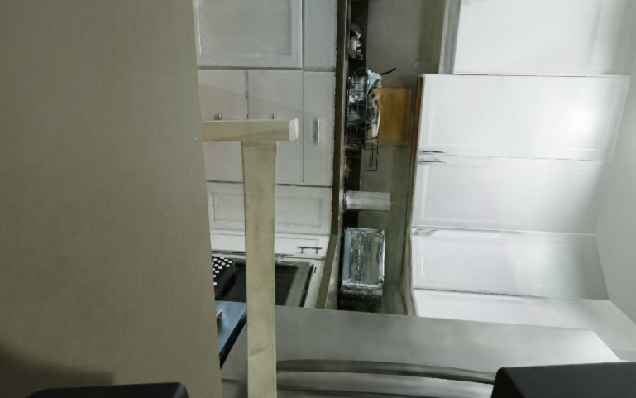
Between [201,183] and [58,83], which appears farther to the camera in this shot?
[201,183]

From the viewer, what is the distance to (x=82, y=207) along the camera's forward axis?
17.8 centimetres

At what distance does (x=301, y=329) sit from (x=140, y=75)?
44.25 inches

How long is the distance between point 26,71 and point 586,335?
4.967ft

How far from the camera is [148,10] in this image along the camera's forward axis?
0.737ft

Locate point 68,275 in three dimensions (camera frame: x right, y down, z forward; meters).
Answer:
(-0.105, 0.032, 0.171)

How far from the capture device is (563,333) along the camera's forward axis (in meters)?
1.26

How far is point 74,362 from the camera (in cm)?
17.7

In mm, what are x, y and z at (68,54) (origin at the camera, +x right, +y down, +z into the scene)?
(-102, -59, 166)

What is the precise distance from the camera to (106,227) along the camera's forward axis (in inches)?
7.70

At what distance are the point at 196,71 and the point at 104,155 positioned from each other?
0.399ft

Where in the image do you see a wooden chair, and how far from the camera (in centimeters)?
(256,208), 56.7 centimeters

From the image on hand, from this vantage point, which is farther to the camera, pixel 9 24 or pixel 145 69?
pixel 145 69

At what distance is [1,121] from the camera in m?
0.14

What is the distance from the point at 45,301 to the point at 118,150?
0.08 m

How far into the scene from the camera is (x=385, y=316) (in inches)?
52.40

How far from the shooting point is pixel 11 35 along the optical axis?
0.458ft
